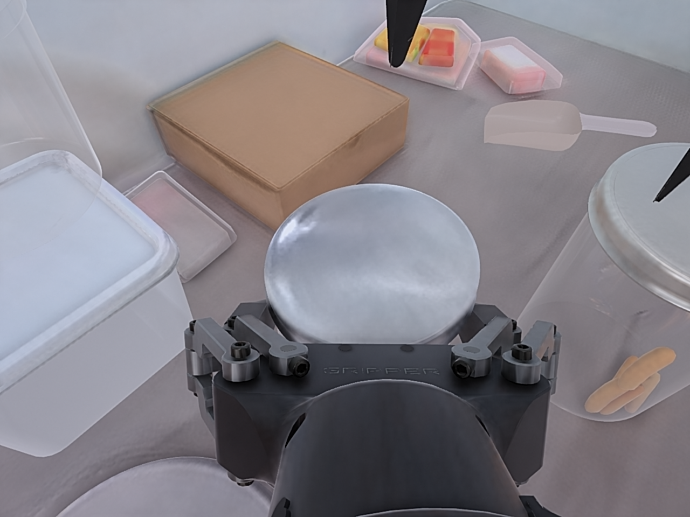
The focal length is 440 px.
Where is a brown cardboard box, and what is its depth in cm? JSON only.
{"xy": [258, 158], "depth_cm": 32.7}
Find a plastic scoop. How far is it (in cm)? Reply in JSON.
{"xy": [568, 123], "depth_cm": 42.8}
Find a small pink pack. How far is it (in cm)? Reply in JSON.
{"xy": [524, 78], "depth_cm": 45.7}
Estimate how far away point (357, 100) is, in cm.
37.4
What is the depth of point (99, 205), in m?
0.245
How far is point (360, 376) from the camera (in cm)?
12.2
